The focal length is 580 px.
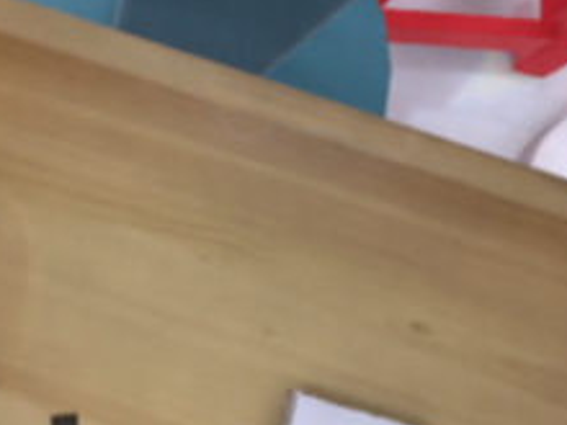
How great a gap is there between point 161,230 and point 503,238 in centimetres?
15.7

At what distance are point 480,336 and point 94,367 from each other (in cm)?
17.5

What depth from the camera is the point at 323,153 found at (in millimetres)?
294

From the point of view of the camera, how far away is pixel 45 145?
24.8 cm

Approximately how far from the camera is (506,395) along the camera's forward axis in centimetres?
31.6

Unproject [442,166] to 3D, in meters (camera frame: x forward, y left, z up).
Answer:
(0.313, -0.064, 0.022)

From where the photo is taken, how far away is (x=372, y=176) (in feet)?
0.988

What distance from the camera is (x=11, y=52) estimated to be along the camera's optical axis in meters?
0.244

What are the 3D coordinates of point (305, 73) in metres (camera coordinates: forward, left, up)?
(0.785, -0.016, 0.175)

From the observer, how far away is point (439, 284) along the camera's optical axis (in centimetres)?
30.9

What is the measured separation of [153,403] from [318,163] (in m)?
0.133

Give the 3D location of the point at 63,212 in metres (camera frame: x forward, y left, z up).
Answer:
(0.249, 0.098, 0.000)

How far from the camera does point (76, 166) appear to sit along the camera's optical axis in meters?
0.252

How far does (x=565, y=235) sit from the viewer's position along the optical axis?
1.086ft

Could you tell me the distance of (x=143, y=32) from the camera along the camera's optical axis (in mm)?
470
